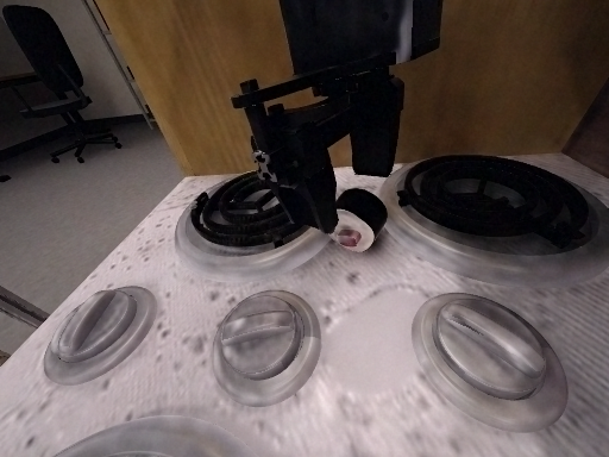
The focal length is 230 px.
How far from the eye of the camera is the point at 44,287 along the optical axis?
1.02m

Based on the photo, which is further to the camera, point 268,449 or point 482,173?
point 482,173

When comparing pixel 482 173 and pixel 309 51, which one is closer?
pixel 309 51

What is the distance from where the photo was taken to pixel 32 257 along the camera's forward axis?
47.11 inches

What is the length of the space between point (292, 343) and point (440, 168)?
0.565 ft

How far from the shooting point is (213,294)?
0.14m

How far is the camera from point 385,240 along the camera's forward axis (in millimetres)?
154

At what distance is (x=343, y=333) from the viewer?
0.365 ft

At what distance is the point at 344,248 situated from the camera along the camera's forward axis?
0.503ft

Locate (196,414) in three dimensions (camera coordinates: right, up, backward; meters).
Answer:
(-0.044, -0.077, -0.094)

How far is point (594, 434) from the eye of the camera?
0.08 metres

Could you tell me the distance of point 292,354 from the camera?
0.328 feet

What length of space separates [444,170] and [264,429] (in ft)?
0.67

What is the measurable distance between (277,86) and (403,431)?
0.12 m

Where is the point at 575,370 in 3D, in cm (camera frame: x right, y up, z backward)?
(10.7, -5.6, -9.0)

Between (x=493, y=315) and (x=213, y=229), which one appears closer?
(x=493, y=315)

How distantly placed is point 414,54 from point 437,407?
122mm
